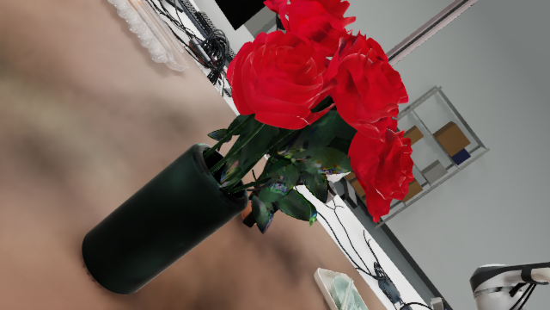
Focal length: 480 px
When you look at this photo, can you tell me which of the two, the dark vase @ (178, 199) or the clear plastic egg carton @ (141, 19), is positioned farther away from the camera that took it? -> clear plastic egg carton
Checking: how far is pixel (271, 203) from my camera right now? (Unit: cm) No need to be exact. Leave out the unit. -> 55
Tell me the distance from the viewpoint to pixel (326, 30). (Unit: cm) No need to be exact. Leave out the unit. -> 44
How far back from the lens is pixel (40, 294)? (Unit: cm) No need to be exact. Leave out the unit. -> 49
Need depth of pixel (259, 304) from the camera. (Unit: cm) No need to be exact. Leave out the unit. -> 85
